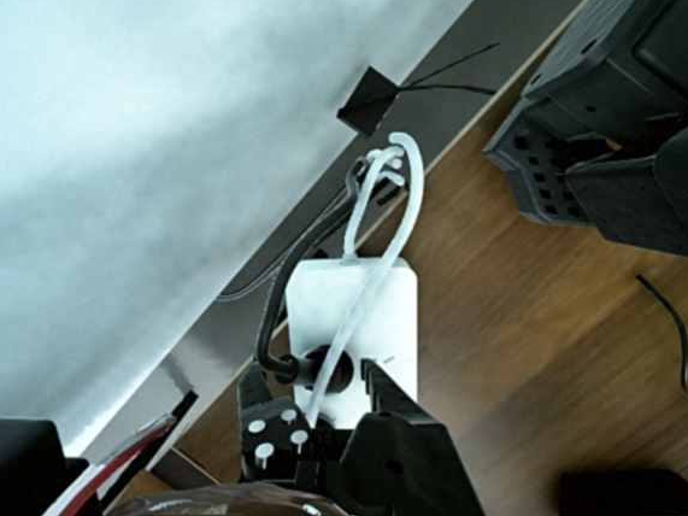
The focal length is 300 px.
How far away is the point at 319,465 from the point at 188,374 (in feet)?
3.876

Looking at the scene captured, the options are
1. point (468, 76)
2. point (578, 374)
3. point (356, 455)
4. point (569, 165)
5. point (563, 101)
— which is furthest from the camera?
point (468, 76)

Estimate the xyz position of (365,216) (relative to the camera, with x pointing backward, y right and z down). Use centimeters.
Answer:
(-93.1, 6.7, -13.3)

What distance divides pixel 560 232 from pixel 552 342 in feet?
0.248

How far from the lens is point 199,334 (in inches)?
40.97

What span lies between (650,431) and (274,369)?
0.895ft

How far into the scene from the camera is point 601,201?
12.0 cm

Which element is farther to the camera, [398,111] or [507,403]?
[398,111]

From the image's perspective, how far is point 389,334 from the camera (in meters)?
0.175

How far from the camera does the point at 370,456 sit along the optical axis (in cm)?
8.2

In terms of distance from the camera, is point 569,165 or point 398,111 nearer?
point 569,165

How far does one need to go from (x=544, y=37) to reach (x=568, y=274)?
96.7 centimetres

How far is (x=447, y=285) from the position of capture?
0.196 m

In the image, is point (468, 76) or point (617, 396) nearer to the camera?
point (617, 396)

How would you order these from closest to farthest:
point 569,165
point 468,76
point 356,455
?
point 356,455 → point 569,165 → point 468,76

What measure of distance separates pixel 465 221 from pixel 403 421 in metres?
0.129

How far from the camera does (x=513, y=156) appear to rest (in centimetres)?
14.2

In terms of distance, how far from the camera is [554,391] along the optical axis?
21.1 cm

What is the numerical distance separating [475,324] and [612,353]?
9.6 cm

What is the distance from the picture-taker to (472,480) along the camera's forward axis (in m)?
0.229

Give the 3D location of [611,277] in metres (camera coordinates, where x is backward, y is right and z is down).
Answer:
(-0.191, 0.172, 0.012)

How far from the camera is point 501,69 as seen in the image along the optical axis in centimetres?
82.5

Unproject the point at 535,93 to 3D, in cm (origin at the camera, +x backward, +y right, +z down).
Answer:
(-11.4, 7.5, -6.5)
